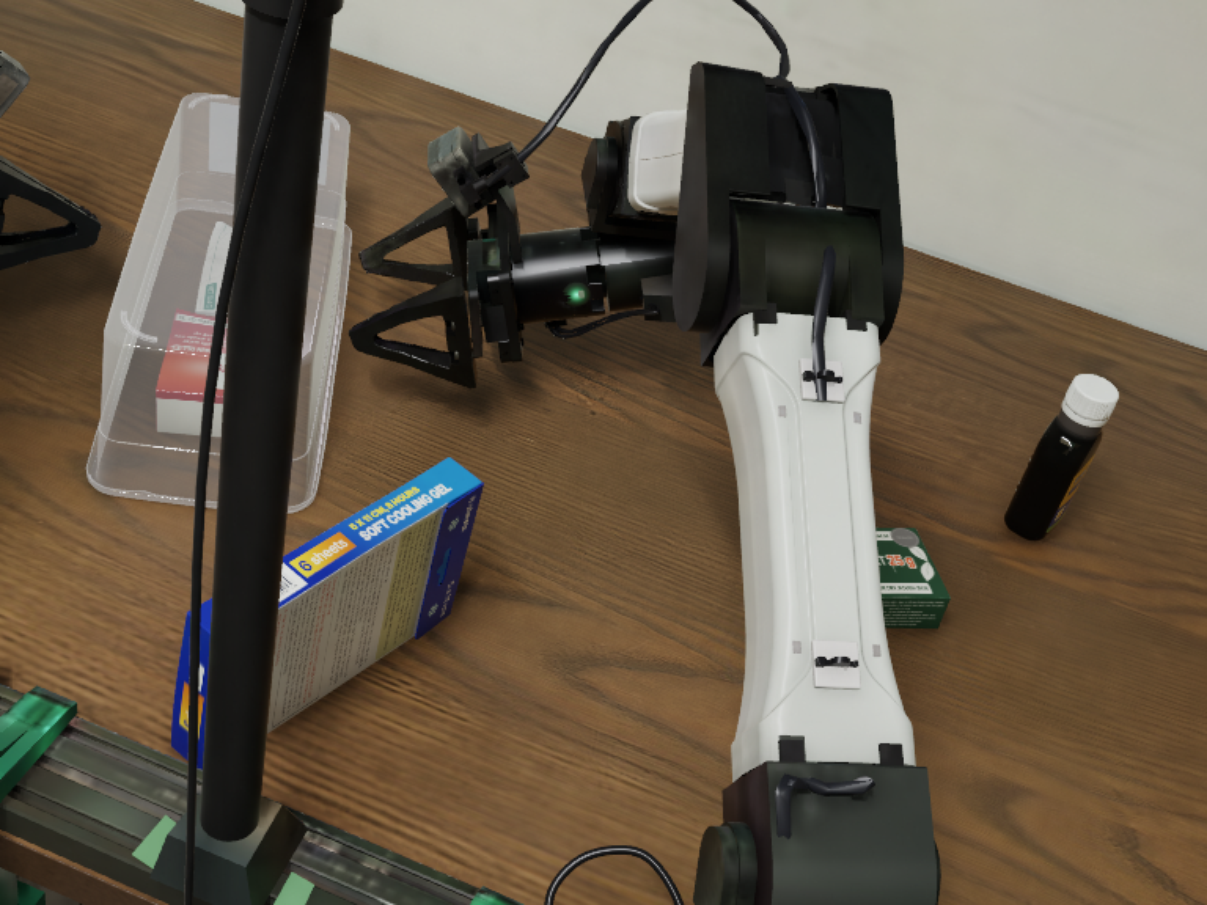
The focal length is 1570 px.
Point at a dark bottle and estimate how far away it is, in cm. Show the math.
Position in the image: (1061, 440)
Edges: (1028, 464), (1076, 489)
Size in pixels = sqrt((1076 - 1028)^2 + (489 - 464)^2) = 54 px
Real size ≈ 3.6 cm
Distance from the camera = focal length * real size / size in pixels = 1570 * 3.6 / 54 = 104.7 cm
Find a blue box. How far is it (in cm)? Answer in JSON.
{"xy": [418, 558], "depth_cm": 80.0}
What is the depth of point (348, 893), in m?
0.708
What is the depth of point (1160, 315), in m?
1.250
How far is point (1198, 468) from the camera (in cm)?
112.2
